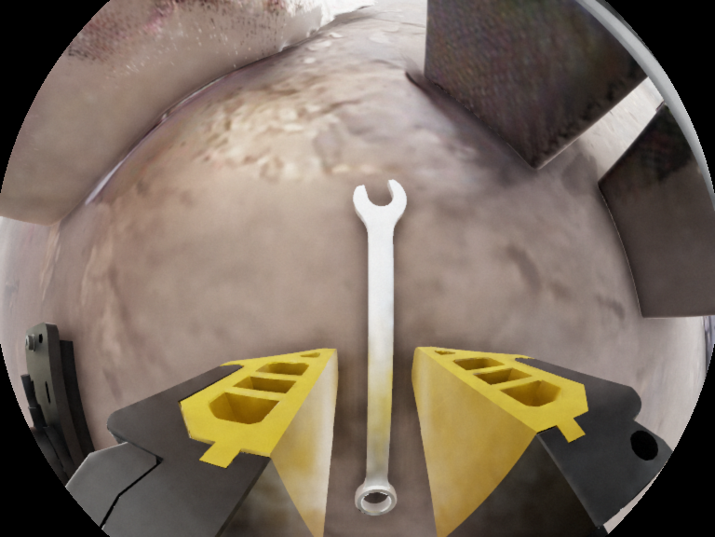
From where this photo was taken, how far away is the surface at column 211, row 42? ~9.5 cm
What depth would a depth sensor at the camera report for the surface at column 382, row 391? ~7.9 cm
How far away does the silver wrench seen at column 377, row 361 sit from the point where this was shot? ~8.2 cm
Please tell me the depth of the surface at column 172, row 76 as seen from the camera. ~10.1 cm
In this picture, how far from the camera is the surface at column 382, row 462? ~7.1 cm
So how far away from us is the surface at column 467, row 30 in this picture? ~7.1 cm
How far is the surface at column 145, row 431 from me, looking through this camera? ~1.9 cm
